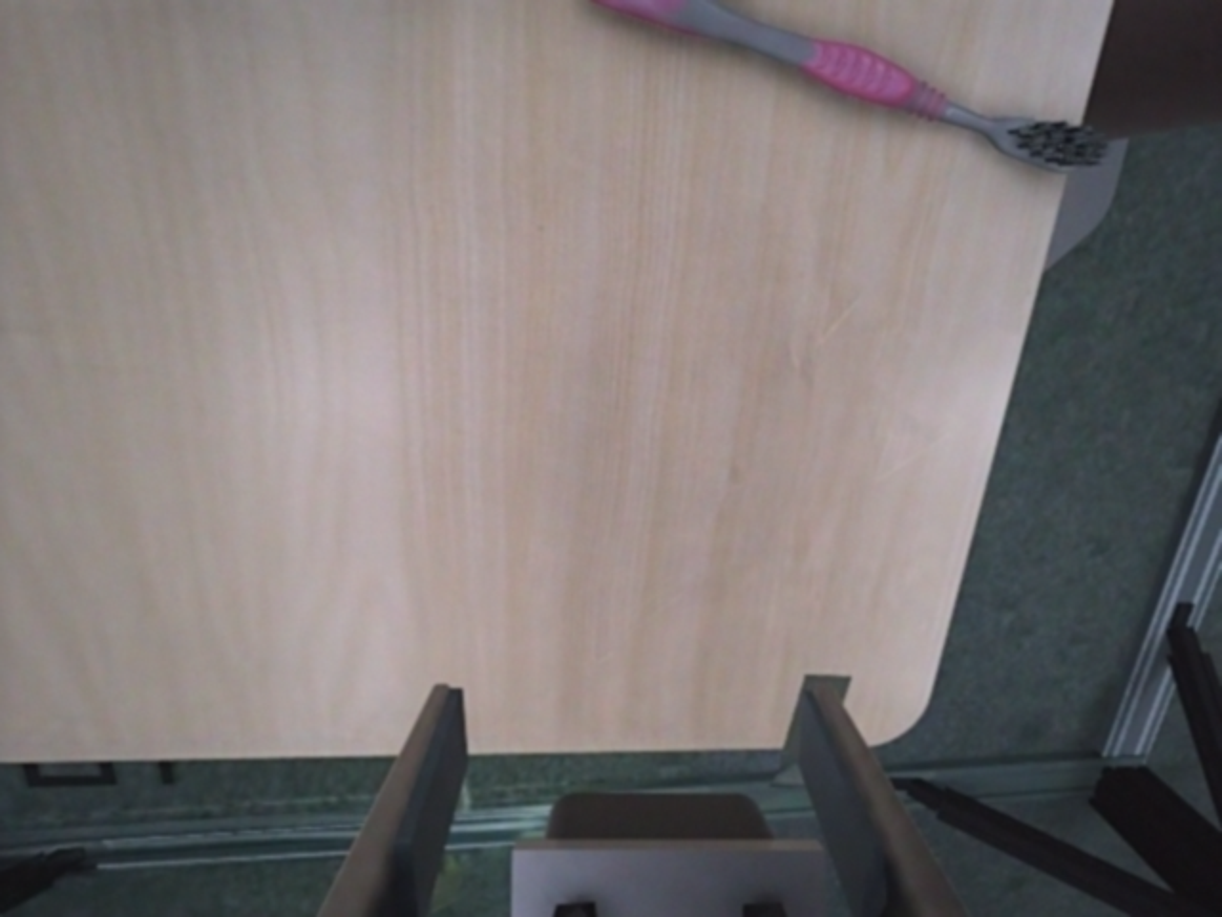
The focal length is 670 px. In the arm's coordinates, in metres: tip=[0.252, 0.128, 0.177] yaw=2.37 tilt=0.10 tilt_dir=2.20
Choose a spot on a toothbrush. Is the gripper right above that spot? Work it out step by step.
Toothbrush: pixel (917, 100)
Where the gripper would land: (595, 531)
Gap right in the picture ≈ 0.103 m
Gap up in the picture ≈ 0.149 m
Picture right, in the arm's axes = (cos(yaw), sin(yaw)) = (cos(2.37), sin(2.37)) = (-0.717, 0.697)
Picture up, in the arm's axes = (-sin(yaw), cos(yaw)) = (-0.697, -0.717)
Move = gap right × picture right + gap up × picture up = 0.103 × (-0.717, 0.697) + 0.149 × (-0.697, -0.717) = (-0.178, -0.035) m
Goal = tip + move = (0.252, 0.128) + (-0.178, -0.035) = (0.074, 0.093) m
Length of the move = √((-0.178)² + (-0.035)²) = 0.181 m
Lined up (within 0.02 m)? 0.181 ≥ 0.02, so no
